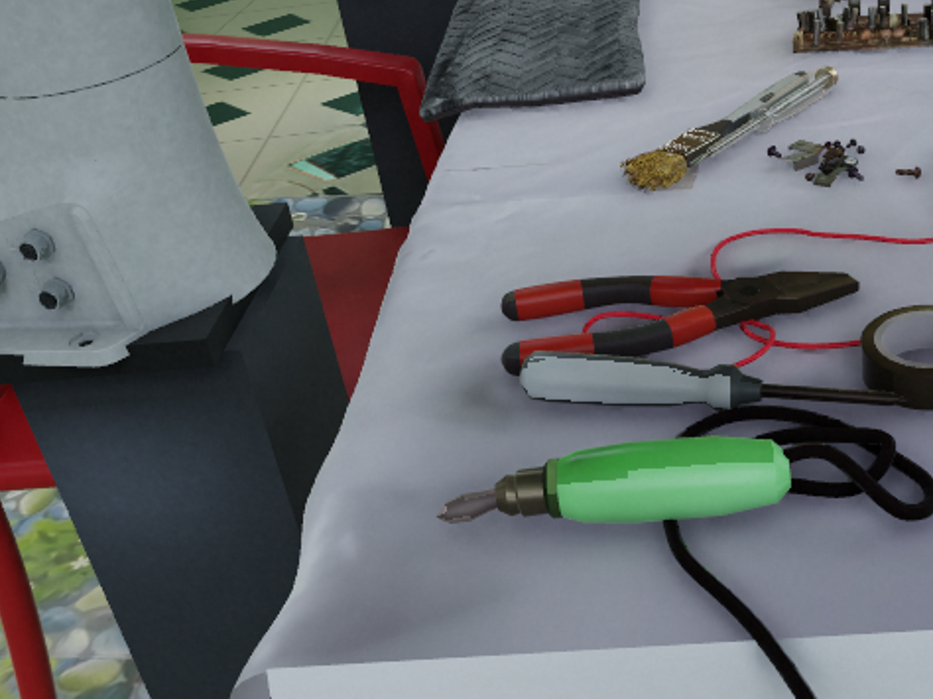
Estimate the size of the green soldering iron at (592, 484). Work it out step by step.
True size ≈ 13.6 cm
Edge pixels: (461, 495), (789, 470)
Apparent size = √((789 - 461)² + (495 - 470)²) = 329 px
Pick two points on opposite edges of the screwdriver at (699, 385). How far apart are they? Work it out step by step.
True size ≈ 17.9 cm
Edge pixels: (519, 374), (907, 399)
Apparent size = √((907 - 519)² + (399 - 374)²) = 389 px
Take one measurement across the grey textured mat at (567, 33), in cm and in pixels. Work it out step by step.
True size ≈ 17.2 cm
Edge pixels: (439, 50), (637, 24)
Apparent size = √((637 - 439)² + (50 - 24)²) = 200 px
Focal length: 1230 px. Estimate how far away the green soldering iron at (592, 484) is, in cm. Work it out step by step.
Depth = focal length · true size / apparent size = 1230 · 13.6 / 329 = 50.8 cm
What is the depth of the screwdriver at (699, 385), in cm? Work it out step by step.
Depth = focal length · true size / apparent size = 1230 · 17.9 / 389 = 56.6 cm
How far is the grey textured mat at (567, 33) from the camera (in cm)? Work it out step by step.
Depth = focal length · true size / apparent size = 1230 · 17.2 / 200 = 105.8 cm
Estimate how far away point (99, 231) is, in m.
0.653
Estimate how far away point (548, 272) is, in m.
0.715
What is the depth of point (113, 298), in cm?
67.0
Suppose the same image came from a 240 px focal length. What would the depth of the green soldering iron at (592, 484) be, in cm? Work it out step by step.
Depth = focal length · true size / apparent size = 240 · 13.6 / 329 = 9.9 cm
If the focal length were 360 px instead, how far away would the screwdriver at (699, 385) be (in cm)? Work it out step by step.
Depth = focal length · true size / apparent size = 360 · 17.9 / 389 = 16.6 cm
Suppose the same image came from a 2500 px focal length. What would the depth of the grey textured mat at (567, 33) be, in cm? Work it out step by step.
Depth = focal length · true size / apparent size = 2500 · 17.2 / 200 = 215.0 cm
